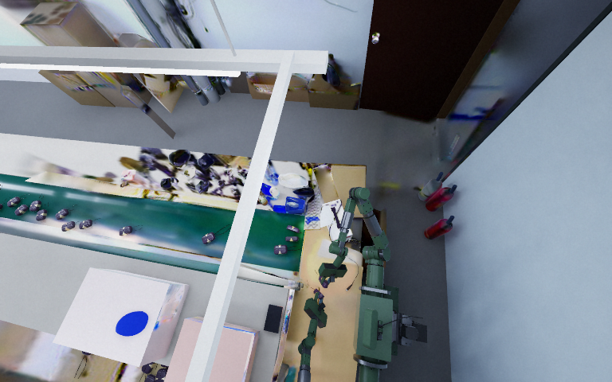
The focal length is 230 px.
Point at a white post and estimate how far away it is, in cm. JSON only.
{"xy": [256, 276], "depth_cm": 62.5}
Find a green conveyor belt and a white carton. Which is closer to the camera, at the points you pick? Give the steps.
Green conveyor belt: at (180, 223), depth ~ 194.8 cm
White carton: at (162, 297), depth ~ 107.5 cm
Depths: 107.5 < 194.8
Closer: white carton
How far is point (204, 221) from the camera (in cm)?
193.0
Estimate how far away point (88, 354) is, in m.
1.590
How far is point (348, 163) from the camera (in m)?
2.872
